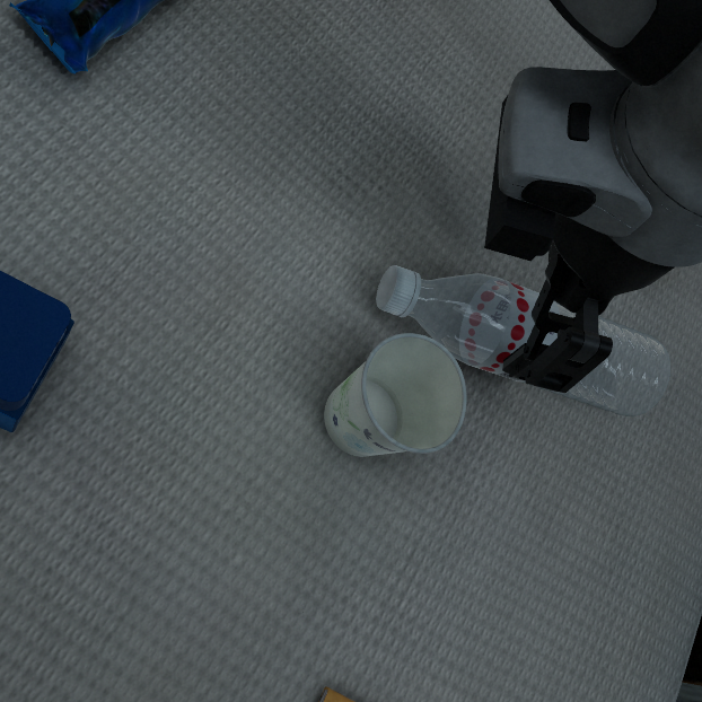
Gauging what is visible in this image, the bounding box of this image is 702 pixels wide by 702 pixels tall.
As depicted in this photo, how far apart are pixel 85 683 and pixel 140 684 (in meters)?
0.03

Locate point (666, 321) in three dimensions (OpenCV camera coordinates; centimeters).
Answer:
(27.0, -2.6, 71.6)

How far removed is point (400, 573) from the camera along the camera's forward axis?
0.55m

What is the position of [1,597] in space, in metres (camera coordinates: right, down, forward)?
(-0.183, 0.130, 0.449)

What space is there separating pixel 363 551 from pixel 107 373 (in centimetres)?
19.5

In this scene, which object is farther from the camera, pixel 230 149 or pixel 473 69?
pixel 473 69

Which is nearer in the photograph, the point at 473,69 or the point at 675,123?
the point at 675,123

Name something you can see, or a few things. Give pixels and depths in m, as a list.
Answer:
- blue packet (70,22): 0.524 m
- white paper cup (421,377): 0.540 m
- blue block (5,362): 0.424 m

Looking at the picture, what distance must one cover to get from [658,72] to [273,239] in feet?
1.00

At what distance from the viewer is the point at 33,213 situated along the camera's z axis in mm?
511

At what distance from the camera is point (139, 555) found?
1.586 feet

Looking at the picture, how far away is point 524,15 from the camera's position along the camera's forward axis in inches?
29.40

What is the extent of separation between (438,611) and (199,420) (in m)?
0.20

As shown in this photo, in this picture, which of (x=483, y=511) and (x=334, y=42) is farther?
(x=334, y=42)

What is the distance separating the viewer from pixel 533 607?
58.3cm

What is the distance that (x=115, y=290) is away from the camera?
52.0 cm

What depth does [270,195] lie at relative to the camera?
23.03 inches

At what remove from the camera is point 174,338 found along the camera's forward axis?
1.730 ft
